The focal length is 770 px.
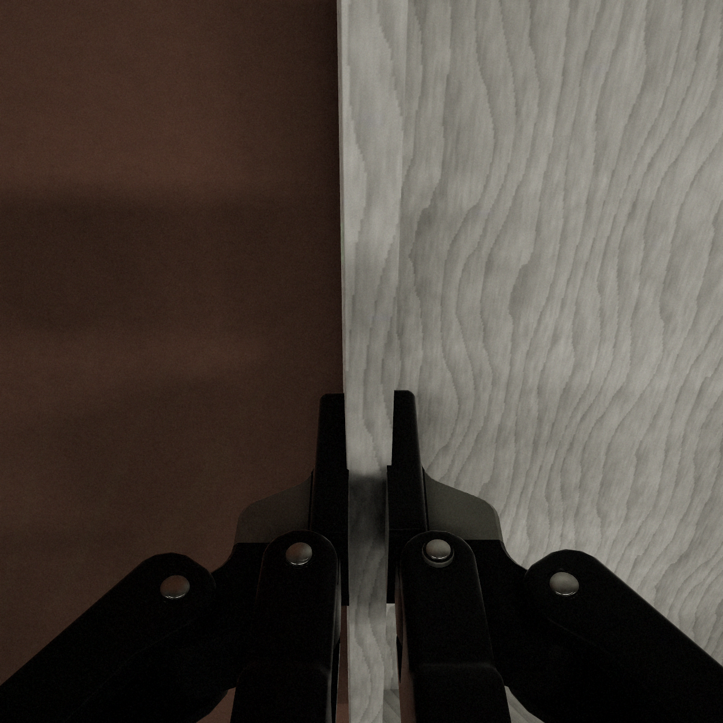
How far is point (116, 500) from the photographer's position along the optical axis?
0.693ft

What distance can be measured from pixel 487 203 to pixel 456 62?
0.03m

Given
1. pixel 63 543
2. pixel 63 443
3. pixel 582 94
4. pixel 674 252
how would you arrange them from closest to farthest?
1. pixel 582 94
2. pixel 674 252
3. pixel 63 443
4. pixel 63 543

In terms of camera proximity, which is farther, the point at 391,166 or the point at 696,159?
the point at 696,159

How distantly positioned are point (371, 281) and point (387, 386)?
0.066 feet

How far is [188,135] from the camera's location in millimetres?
149

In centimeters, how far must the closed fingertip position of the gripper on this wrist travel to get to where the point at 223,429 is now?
5.0

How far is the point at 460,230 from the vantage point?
0.15 metres

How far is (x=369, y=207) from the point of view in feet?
0.35

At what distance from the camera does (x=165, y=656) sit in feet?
0.38

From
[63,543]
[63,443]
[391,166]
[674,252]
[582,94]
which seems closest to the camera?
[391,166]

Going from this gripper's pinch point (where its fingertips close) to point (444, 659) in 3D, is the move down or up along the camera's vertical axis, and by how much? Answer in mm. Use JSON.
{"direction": "down", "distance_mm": 27}

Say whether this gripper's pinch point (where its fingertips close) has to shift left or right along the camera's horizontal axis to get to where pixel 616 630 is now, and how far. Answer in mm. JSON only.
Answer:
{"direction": "right", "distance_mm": 35}

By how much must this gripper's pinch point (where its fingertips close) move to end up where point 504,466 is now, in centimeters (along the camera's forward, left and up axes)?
(3.1, -3.5, -1.3)

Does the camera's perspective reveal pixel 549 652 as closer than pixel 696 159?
Yes

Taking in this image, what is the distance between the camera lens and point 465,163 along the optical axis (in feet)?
0.47

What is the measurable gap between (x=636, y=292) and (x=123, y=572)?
0.543 feet

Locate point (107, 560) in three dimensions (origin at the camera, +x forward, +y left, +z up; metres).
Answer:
(0.227, 0.075, -0.059)

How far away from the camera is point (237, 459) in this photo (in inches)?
7.98

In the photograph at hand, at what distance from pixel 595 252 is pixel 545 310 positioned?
1.6 centimetres

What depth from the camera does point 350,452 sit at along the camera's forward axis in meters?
0.14

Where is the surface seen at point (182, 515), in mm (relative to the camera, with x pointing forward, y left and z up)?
(216, 50, -43)

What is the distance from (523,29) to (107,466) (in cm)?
14.7

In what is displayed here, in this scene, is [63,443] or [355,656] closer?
[355,656]

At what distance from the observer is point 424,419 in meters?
0.18

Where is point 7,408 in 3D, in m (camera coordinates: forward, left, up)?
(0.191, 0.088, -0.012)

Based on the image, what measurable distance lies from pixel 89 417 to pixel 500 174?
0.384ft
